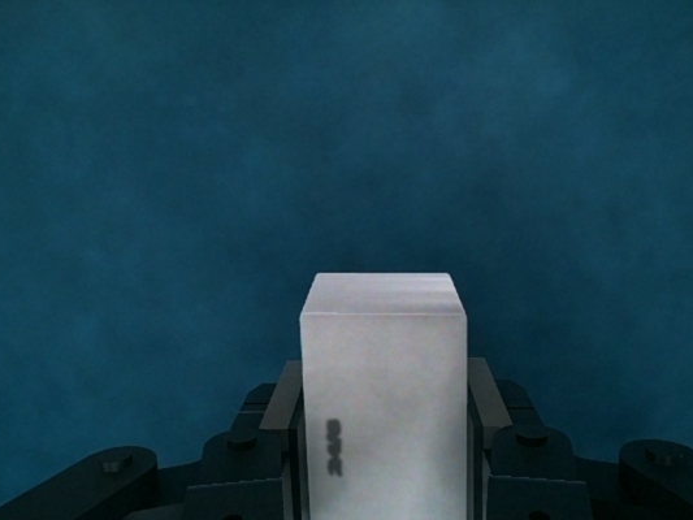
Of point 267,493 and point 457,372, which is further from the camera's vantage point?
point 457,372

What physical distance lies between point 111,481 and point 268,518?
3.2 cm

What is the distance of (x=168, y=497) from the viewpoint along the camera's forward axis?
109mm

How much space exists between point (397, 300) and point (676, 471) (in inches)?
2.14

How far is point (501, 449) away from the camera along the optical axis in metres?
0.109

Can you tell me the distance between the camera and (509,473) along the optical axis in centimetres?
10.2

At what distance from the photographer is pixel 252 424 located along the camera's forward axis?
5.25 inches

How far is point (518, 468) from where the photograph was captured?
103 mm

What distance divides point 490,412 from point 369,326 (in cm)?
2.6

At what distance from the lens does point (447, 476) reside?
0.131m

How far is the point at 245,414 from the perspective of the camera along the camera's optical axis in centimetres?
13.8

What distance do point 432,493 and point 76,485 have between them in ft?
0.203

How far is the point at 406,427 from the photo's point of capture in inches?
5.09

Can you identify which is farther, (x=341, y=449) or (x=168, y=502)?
(x=341, y=449)

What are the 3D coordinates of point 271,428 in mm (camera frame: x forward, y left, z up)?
(122, 13, -28)

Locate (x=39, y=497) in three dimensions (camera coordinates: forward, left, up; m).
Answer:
(0.101, 0.042, -0.033)
